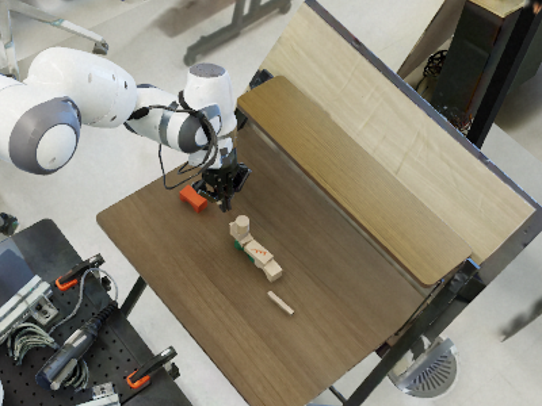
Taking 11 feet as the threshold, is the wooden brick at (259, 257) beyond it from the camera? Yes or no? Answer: No
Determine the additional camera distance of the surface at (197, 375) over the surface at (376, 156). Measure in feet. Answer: 1.8
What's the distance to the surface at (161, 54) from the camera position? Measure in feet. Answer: 9.9
